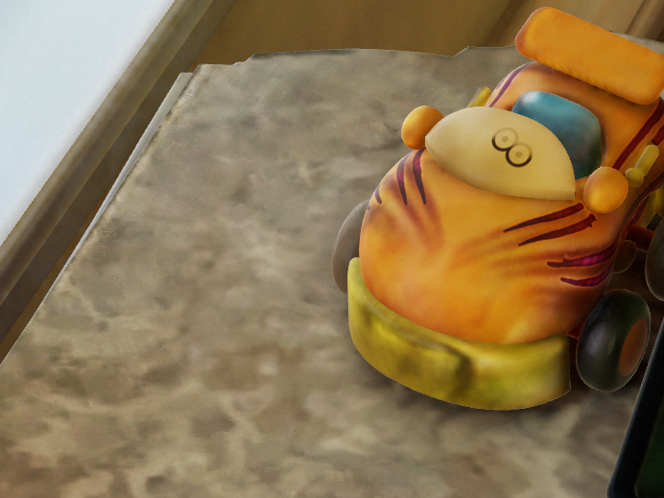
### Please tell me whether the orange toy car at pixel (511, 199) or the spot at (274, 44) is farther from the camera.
the spot at (274, 44)

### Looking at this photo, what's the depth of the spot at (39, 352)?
roughly 45.8 inches

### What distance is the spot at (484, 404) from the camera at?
roughly 44.2 inches

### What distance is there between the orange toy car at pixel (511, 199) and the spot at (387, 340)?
roughly 2.2 inches

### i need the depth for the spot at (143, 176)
roughly 48.0 inches

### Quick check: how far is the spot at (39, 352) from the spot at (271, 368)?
roughly 2.8 inches

